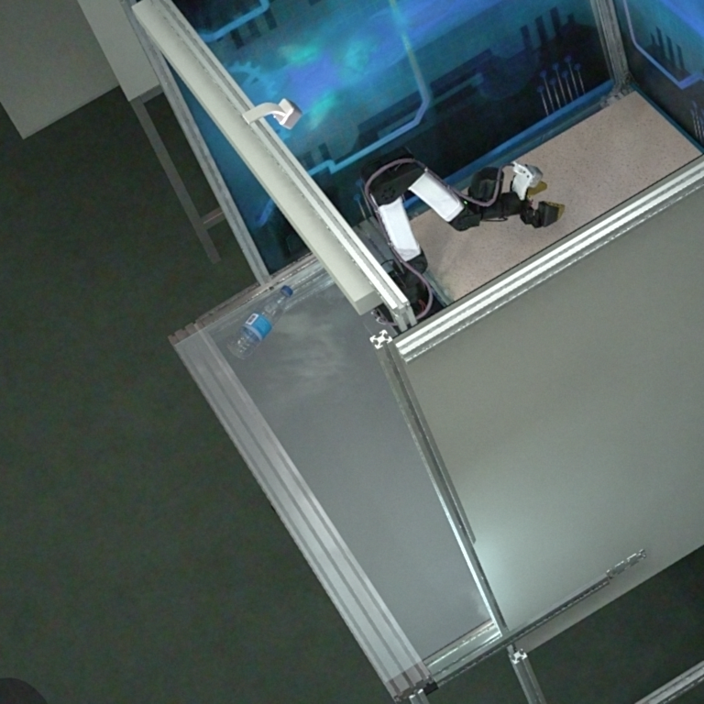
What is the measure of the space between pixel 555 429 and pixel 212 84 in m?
0.949

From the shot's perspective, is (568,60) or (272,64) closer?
(272,64)

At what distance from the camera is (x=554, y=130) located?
4800 mm

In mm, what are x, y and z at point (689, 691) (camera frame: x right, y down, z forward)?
(805, 809, 4465)

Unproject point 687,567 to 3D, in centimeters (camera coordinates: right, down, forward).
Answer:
(83.7, 54.0, 468.3)

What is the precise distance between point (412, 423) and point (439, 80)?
1.453 meters

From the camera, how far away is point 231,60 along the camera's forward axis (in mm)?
4202

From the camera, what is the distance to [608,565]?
382.9 centimetres

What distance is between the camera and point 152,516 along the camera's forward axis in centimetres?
528.5

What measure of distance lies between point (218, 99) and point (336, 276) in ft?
1.910

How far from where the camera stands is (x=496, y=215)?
4.372 m

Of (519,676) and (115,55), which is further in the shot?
(115,55)

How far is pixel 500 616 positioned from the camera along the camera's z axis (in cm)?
378.9

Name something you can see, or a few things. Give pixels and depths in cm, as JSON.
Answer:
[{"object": "clear water bottle", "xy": [269, 315], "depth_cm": 450.2}]

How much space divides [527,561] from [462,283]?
96.1 cm

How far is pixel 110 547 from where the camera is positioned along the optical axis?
5257mm

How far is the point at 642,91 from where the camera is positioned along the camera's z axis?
15.578ft

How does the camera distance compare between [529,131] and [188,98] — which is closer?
[188,98]
